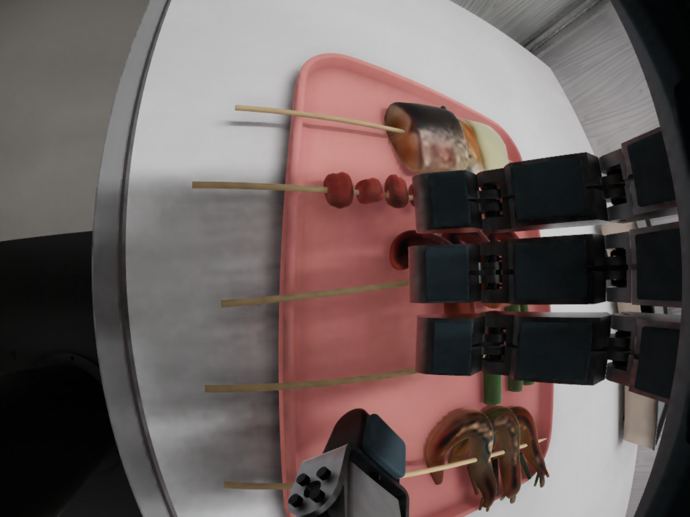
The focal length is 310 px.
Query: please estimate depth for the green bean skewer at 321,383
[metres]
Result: 0.123 m
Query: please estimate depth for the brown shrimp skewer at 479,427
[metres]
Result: 0.151 m
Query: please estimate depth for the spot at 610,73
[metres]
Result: 0.375 m
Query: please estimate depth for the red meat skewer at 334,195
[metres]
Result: 0.143 m
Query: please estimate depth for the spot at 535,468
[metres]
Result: 0.163 m
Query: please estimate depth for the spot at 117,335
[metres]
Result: 0.118 m
